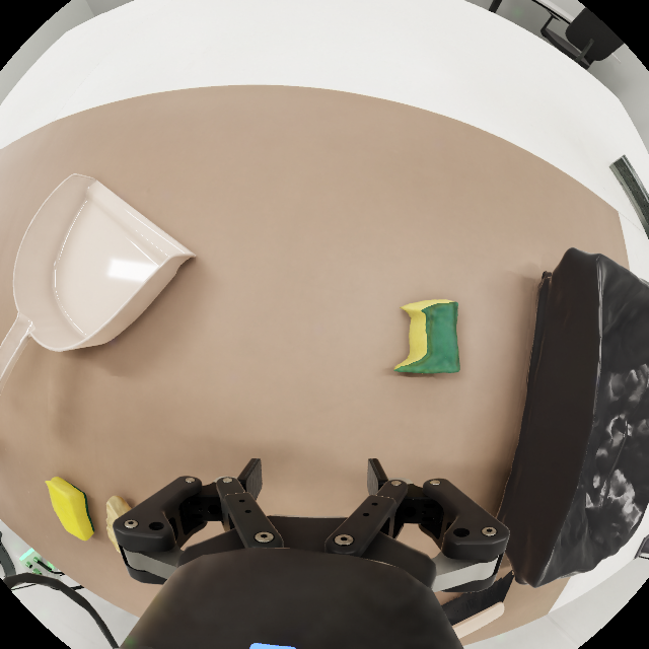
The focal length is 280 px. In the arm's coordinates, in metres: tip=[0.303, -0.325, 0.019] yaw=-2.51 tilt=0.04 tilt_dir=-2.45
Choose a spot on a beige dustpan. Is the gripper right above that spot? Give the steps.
Beige dustpan: pixel (68, 268)
Spot straight below the gripper: (313, 441)
Offset right in the image ≈ -0.303 m
Offset up in the image ≈ 0.170 m
Image right, in the arm's axes = (cos(yaw), sin(yaw)) = (cos(-2.51), sin(-2.51)) = (-0.807, -0.590)
Image up, in the arm's axes = (-sin(yaw), cos(yaw)) = (0.590, -0.807)
Move = offset right × image right + offset up × image up = -0.303 × (-0.807, -0.590) + 0.170 × (0.590, -0.807) = (0.345, 0.042) m
New position = tip + move = (0.303, -0.325) + (0.345, 0.042) = (0.648, -0.283) m
Distance to move = √(0.345² + 0.042²) = 0.348 m
Lined up (within 0.02 m)? 0.348 ≥ 0.02, so no
